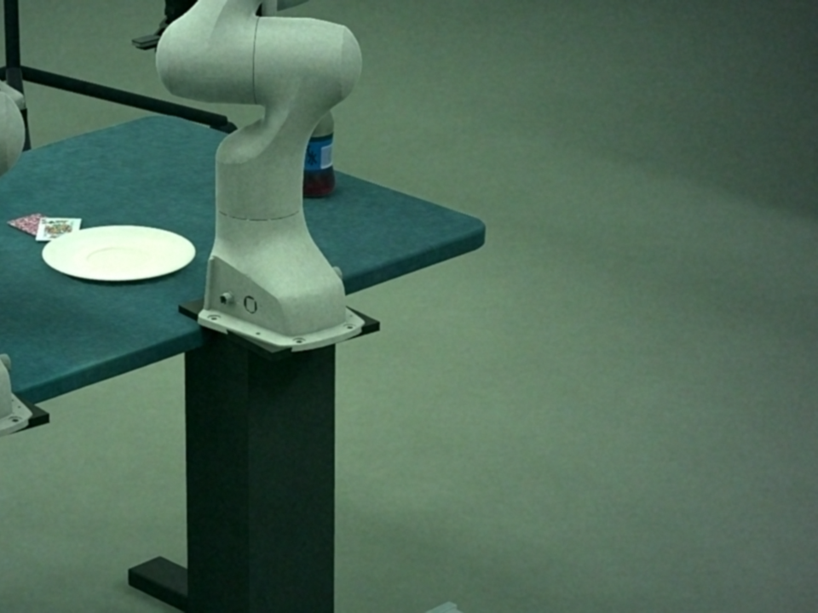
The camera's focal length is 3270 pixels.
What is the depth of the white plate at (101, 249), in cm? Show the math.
Actual size ≈ 20.4 cm
Edge pixels: (42, 252), (195, 252)
Apparent size = 195 − 42 = 153 px
Depth = focal length × actual size ÷ apparent size = 3270 × 20.4 ÷ 153 = 436.0 cm
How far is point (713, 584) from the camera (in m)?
5.088
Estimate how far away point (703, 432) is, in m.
5.630
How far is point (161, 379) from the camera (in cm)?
585.8
